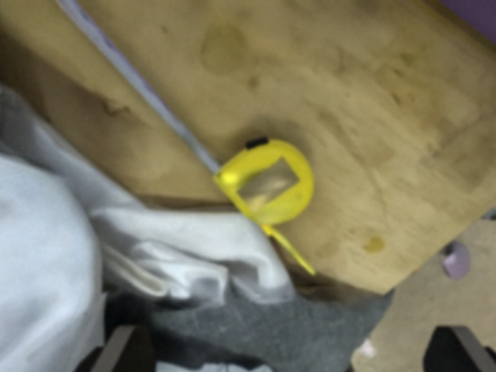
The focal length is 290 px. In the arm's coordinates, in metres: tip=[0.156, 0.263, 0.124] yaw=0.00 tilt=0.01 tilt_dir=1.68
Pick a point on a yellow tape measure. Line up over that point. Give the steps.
Yellow tape measure: pixel (268, 172)
Spot straight below the gripper: (279, 190)
Offset right in the picture ≈ -0.007 m
Offset up in the picture ≈ 0.013 m
Picture right, in the arm's axes = (cos(yaw), sin(yaw)) = (cos(0.00), sin(0.00)) = (1.000, 0.000)
Picture up, in the arm's axes = (-sin(yaw), cos(yaw)) = (0.000, 1.000)
Move = offset right × picture right + offset up × picture up = -0.007 × (1.000, 0.000) + 0.013 × (0.000, 1.000) = (-0.007, 0.013) m
New position = tip + move = (0.156, 0.263) + (-0.007, 0.013) = (0.149, 0.276) m
Length of the move = √((-0.007)² + 0.013²) = 0.015 m
Lined up before the move (within 0.02 m)? 0.015 < 0.02, so yes
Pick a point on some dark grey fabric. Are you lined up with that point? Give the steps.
Dark grey fabric: pixel (314, 338)
Spot straight below the gripper: (279, 190)
Offset right in the picture ≈ 0.033 m
Offset up in the picture ≈ -0.141 m
Picture right, in the arm's axes = (cos(yaw), sin(yaw)) = (cos(0.00), sin(0.00)) = (1.000, 0.000)
Picture up, in the arm's axes = (-sin(yaw), cos(yaw)) = (0.000, 1.000)
Move = offset right × picture right + offset up × picture up = 0.033 × (1.000, 0.000) + (-0.141) × (0.000, 1.000) = (0.033, -0.141) m
New position = tip + move = (0.156, 0.263) + (0.033, -0.141) = (0.189, 0.122) m
Length of the move = √(0.033² + (-0.141)²) = 0.145 m
Lined up (within 0.02 m)? 0.145 ≥ 0.02, so no
